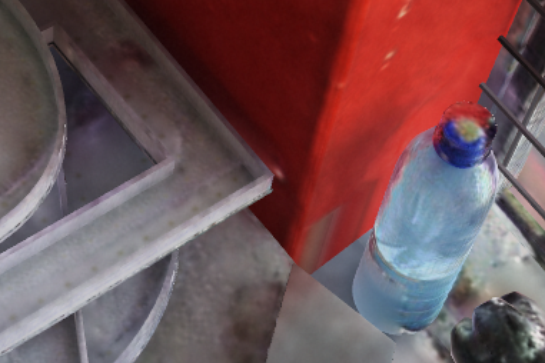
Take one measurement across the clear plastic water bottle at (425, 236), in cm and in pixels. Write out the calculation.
Actual span ≈ 5.8 cm
Endpoints: (377, 215), (467, 254)
Span in pixels = √((467 − 377)² + (254 − 215)²) = 98 px
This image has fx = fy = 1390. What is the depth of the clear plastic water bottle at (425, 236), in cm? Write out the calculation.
Depth = focal length × actual span / span in pixels = 1390 × 5.8 / 98 = 82.3 cm
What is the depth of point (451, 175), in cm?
76.0
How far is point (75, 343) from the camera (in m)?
0.75
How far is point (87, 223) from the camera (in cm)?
76.2
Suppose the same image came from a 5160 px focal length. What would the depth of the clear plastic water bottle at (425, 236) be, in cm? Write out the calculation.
Depth = focal length × actual span / span in pixels = 5160 × 5.8 / 98 = 305.4 cm
